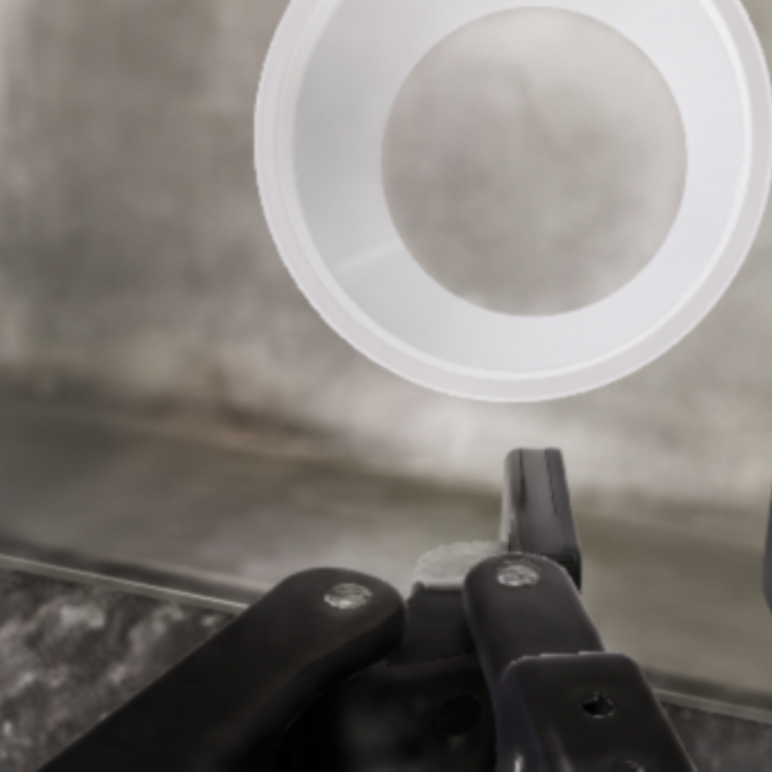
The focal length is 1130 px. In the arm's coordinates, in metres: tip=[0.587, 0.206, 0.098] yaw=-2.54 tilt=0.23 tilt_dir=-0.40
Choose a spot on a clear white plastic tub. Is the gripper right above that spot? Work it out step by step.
Clear white plastic tub: at (316, 212)
Where the gripper would land: (638, 378)
Offset right in the picture ≈ -0.083 m
Offset up in the picture ≈ 0.042 m
Picture right, in the arm's axes = (cos(yaw), sin(yaw)) = (cos(-2.54), sin(-2.54)) = (-0.824, -0.566)
Picture up, in the arm's axes = (-sin(yaw), cos(yaw)) = (0.566, -0.824)
Move = offset right × picture right + offset up × picture up = -0.083 × (-0.824, -0.566) + 0.042 × (0.566, -0.824) = (0.092, 0.012) m
New position = tip + move = (0.587, 0.206) + (0.092, 0.012) = (0.679, 0.218) m
Distance to move = √(0.092² + 0.012²) = 0.093 m
Lined up (within 0.02 m)? 0.093 ≥ 0.02, so no
